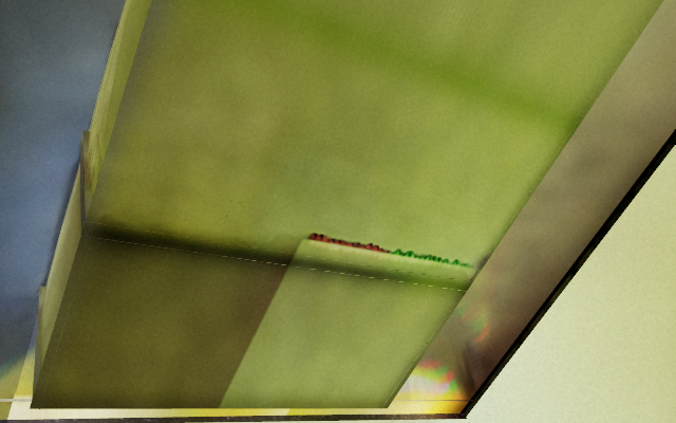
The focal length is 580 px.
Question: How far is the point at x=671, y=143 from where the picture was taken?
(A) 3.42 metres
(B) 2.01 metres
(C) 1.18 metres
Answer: B

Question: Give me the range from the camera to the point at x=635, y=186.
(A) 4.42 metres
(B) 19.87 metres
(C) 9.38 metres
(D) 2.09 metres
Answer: D

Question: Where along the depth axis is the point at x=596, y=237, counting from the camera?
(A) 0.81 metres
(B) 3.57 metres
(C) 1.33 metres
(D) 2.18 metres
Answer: D

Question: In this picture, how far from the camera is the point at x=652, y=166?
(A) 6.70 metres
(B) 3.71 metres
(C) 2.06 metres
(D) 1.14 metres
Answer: C

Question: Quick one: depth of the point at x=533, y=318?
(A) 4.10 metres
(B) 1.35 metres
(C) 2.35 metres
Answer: C

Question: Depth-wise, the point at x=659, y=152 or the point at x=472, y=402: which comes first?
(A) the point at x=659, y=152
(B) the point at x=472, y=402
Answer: A

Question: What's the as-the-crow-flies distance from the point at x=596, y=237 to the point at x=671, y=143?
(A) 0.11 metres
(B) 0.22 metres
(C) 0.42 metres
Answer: C

